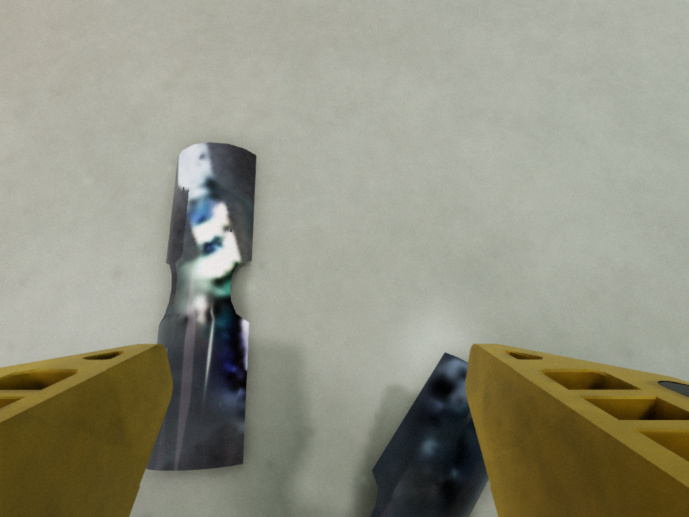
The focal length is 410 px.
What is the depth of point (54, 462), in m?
0.061
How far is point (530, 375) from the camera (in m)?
0.070
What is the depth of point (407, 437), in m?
0.136
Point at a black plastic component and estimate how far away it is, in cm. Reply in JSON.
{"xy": [202, 430], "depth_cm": 13.2}
